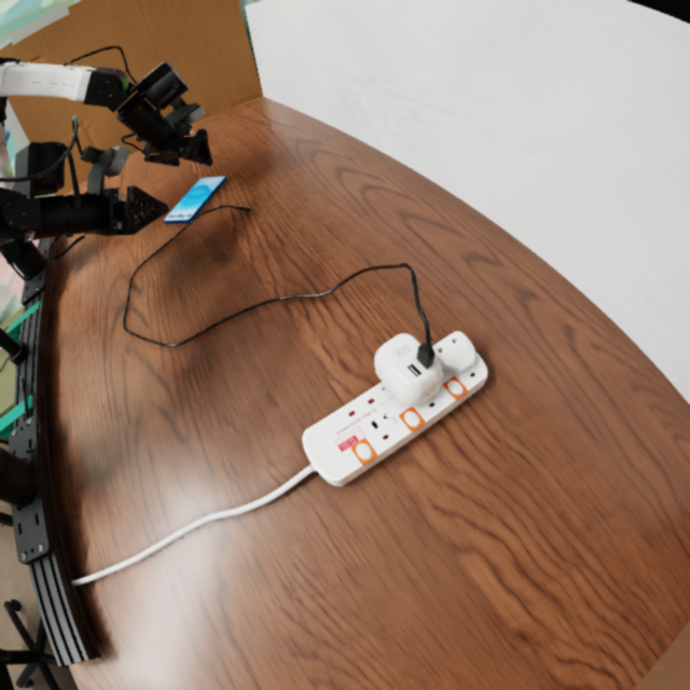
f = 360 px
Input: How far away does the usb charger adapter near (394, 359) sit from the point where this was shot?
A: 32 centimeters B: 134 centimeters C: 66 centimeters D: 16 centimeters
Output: A
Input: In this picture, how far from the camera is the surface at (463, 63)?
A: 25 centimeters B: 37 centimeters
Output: B
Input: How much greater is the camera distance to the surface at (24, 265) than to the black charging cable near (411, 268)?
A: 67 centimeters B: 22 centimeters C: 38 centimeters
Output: B
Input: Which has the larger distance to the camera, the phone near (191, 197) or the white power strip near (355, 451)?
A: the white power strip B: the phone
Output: B
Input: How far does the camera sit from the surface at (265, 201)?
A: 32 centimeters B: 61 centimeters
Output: B
